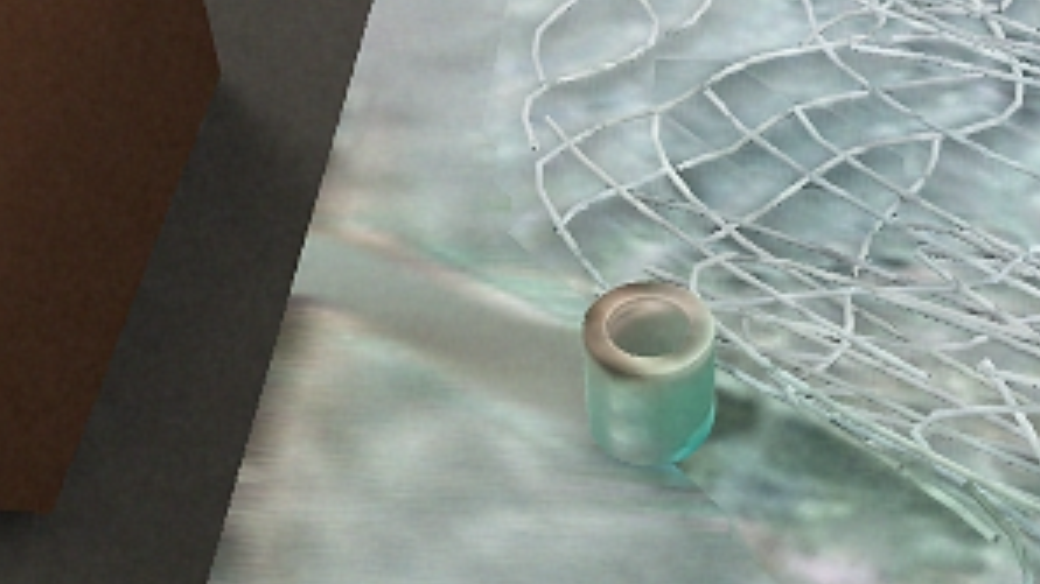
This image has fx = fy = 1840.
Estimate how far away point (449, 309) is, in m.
0.82
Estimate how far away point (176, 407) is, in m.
1.81
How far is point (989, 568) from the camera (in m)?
0.65
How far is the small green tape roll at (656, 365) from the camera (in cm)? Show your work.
Actual size: about 7.4 cm
Opposite edges: (647, 280), (647, 464)
Apparent size = 464 - 280 = 184 px
Distance = focal length * actual size / apparent size = 1840 * 7.4 / 184 = 74.0 cm
